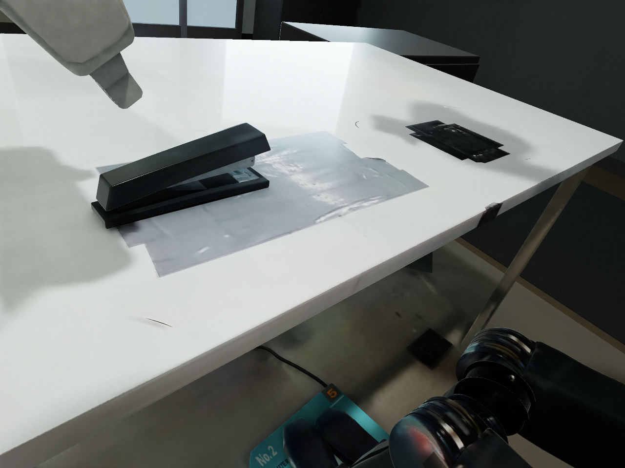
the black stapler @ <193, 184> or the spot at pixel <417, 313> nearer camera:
The black stapler @ <193, 184>
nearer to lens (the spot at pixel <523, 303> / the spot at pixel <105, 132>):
The spot at pixel <105, 132>
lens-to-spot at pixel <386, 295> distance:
144.4 cm
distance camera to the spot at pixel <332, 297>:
33.4 cm
